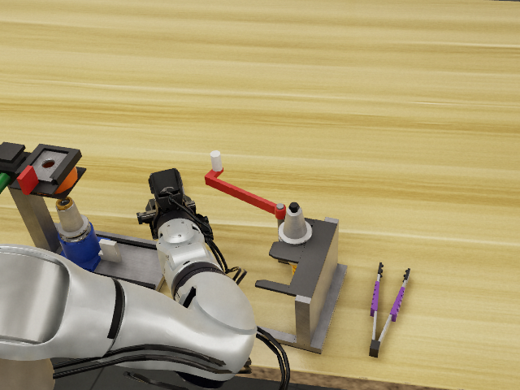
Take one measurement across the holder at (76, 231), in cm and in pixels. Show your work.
True size ≈ 3.7 cm
Edge pixels: (57, 224), (83, 214)
Size in pixels = √((83 − 57)² + (224 − 214)²) = 28 px
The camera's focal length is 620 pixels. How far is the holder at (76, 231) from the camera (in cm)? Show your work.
Depth = focal length × true size ÷ size in pixels = 620 × 3.7 ÷ 28 = 81.9 cm
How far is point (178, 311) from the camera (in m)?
0.51
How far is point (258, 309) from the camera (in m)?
0.83
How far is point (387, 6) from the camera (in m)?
1.42
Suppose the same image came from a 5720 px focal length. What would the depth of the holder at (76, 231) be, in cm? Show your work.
Depth = focal length × true size ÷ size in pixels = 5720 × 3.7 ÷ 28 = 755.9 cm
